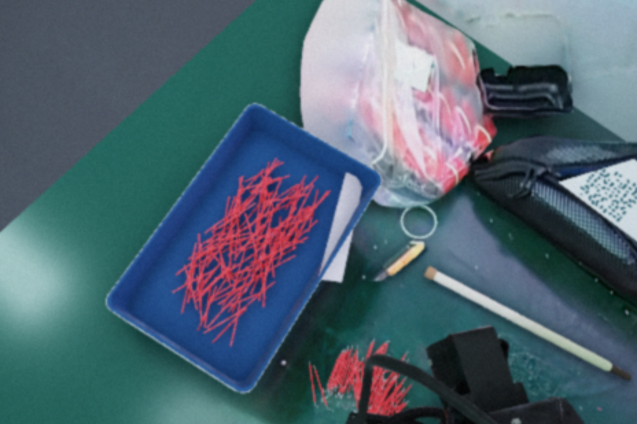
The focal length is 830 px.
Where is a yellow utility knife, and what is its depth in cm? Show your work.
Position in the image: (402, 253)
Edges: (373, 281), (422, 241)
Apparent size = √((422 − 373)² + (281 − 241)²) = 63 px
Physical size ≈ 7.3 cm
Distance from the camera = focal length × physical size / apparent size = 830 × 7.3 / 63 = 96.2 cm
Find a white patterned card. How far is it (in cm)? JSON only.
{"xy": [633, 196], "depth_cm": 90.3}
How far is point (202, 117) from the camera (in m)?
0.993
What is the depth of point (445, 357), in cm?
67.2
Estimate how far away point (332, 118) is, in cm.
96.4
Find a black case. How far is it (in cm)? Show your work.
Position in the image: (533, 103)
Edges: (480, 95), (572, 90)
Apparent size = √((572 − 480)² + (95 − 90)²) = 92 px
Physical size ≈ 11.0 cm
Distance from the camera = focal length × physical size / apparent size = 830 × 11.0 / 92 = 99.2 cm
